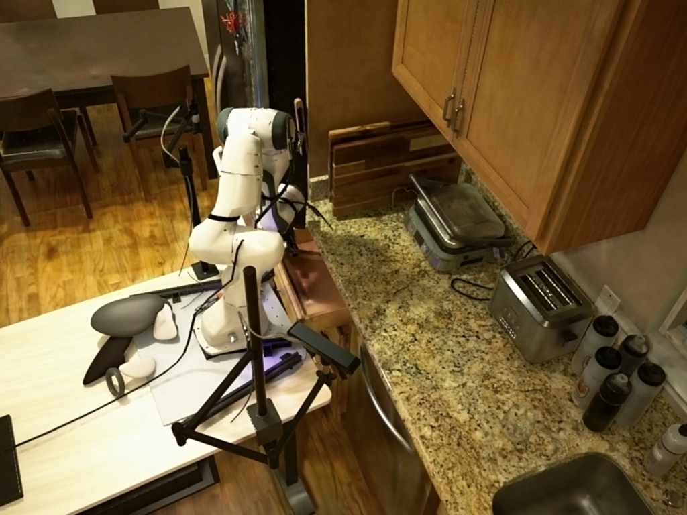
Seen from the camera, the chair at x=33, y=114 lies at a depth of 3.00 metres.
Seen from the camera, the cabinet door at x=533, y=66 lies at a depth of 1.34 metres.
Seen from the camera, pixel x=4, y=317 lies at a depth of 3.01 metres.
Seen from the camera, pixel x=409, y=241 lies at a depth of 2.19 metres.
Seen from the camera, the silver toaster at x=550, y=332 lies at a depth of 1.71 metres.
Seen from the camera, pixel x=550, y=42 lies at a depth of 1.27 metres.
Looking through the camera, pixel x=410, y=254 is about 2.14 metres away.
